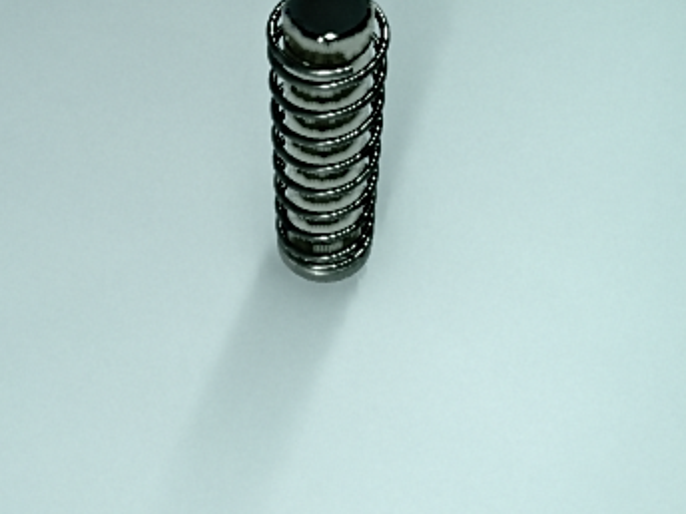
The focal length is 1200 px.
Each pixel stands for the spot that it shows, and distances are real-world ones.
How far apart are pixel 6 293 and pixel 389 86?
77 mm

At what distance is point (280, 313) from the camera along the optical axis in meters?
0.193

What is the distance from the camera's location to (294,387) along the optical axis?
0.187 meters

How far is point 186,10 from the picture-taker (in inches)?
8.88

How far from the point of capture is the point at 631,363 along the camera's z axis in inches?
7.51

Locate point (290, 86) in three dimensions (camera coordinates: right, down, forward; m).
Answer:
(-0.007, -0.023, 0.159)

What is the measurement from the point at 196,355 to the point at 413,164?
2.02 inches

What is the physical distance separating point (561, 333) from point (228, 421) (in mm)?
54

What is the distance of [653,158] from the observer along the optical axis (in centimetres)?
21.0

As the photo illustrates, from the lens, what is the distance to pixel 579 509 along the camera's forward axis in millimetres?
179

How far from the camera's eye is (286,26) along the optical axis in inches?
5.88

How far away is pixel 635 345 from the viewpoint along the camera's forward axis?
0.631 ft

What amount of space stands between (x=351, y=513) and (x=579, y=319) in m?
0.048

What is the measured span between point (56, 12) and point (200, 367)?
8.1 cm

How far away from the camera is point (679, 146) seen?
21.2 centimetres

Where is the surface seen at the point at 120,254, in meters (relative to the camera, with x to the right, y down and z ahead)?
(-0.037, 0.000, 0.198)

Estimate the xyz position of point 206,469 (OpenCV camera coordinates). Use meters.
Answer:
(-0.020, 0.032, 0.180)

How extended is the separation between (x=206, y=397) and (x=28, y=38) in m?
0.082
